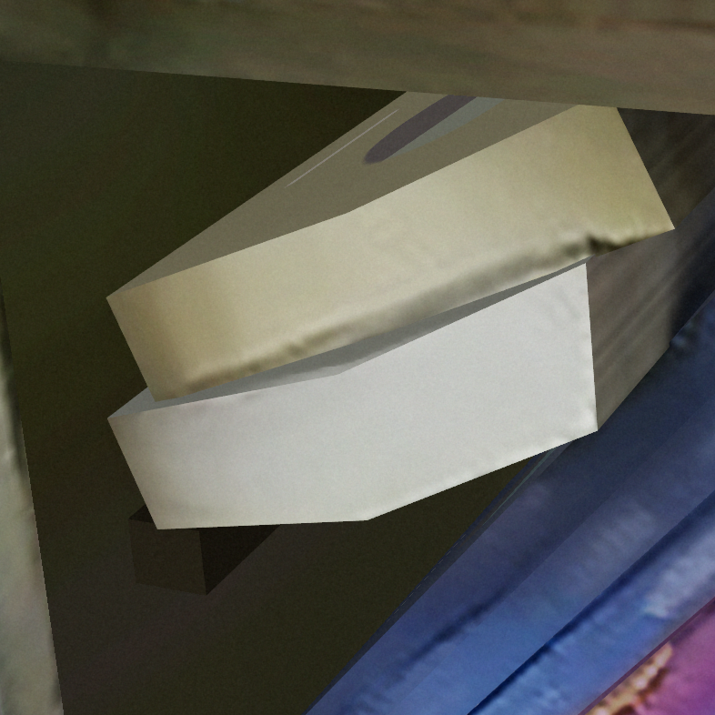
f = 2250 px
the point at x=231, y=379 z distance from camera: 46.8 cm
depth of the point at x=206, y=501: 47.7 cm
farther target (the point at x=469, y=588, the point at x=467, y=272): the point at x=469, y=588
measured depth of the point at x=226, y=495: 47.4 cm
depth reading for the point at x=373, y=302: 44.5 cm
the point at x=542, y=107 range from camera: 43.5 cm
